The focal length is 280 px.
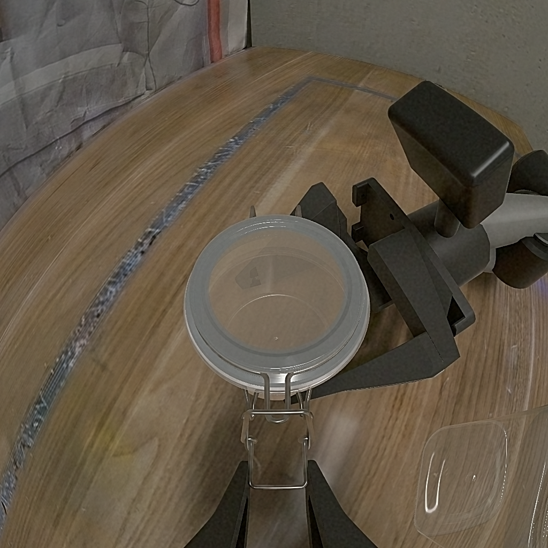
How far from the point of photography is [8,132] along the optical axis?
0.213 meters

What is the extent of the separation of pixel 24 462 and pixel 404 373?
288 millimetres

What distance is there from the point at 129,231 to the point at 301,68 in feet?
1.595

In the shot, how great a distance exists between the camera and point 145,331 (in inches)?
7.34

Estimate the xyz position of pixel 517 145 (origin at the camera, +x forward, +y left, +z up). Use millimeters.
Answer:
(350, -478, 253)

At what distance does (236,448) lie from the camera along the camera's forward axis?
14.7cm

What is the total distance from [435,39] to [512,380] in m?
0.676

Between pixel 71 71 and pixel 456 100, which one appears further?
pixel 71 71

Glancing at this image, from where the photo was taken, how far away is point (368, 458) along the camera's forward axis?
0.460 feet

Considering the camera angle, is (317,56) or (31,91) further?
(317,56)

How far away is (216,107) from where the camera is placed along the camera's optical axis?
360 mm

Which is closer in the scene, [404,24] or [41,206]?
[41,206]

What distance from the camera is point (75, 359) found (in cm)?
17.3

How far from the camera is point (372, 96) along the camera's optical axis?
1.274 ft

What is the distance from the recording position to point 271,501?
12.8 centimetres

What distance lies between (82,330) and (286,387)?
188 mm

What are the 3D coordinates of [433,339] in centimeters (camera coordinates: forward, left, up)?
(10.4, -6.9, -2.9)
